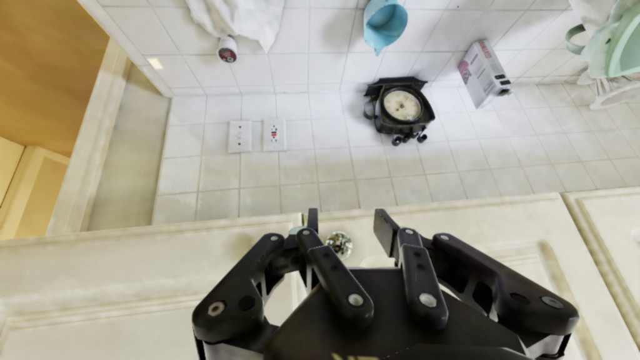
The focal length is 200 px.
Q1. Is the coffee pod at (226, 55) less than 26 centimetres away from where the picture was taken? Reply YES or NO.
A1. NO

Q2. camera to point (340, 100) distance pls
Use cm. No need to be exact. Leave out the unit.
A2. 70

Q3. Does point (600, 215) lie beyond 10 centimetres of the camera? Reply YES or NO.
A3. YES

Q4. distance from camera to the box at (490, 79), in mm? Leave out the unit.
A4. 549

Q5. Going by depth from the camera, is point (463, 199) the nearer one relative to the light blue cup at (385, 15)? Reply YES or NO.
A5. NO

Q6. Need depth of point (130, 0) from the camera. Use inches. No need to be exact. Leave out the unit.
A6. 16

